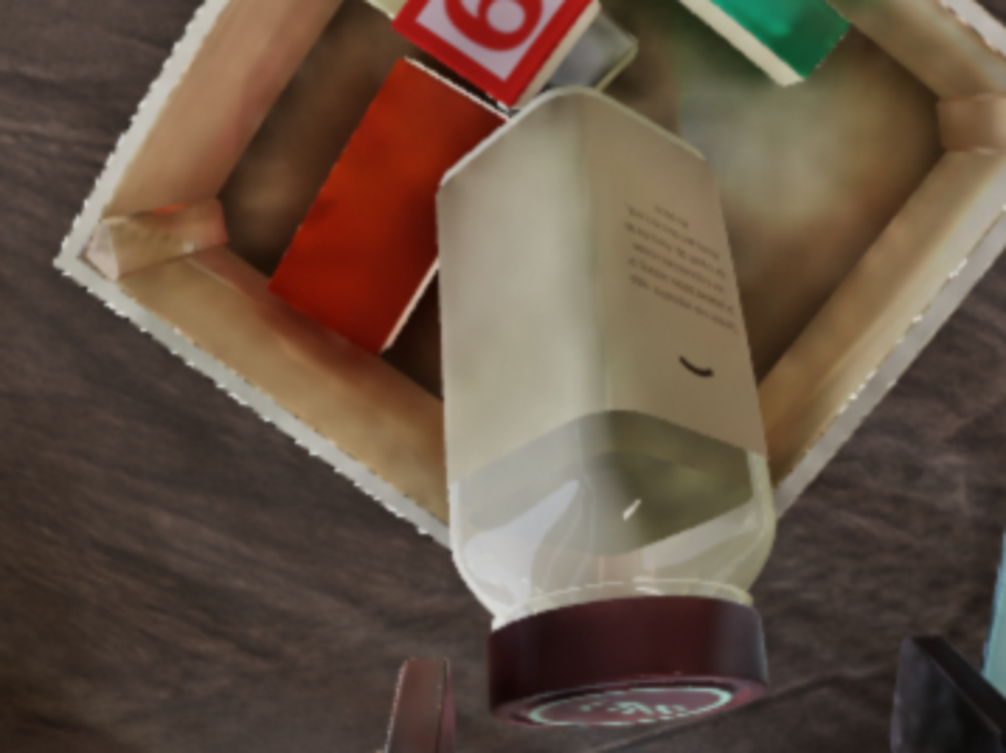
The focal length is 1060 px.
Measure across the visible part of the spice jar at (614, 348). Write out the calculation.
Physical size: about 5.3 cm
Edge pixels: (441, 364), (746, 337)
Apparent size = sqrt((746 - 441)^2 + (364 - 337)^2) = 306 px
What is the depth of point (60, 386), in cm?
25.3
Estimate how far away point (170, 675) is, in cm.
27.9
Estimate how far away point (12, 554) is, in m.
0.272
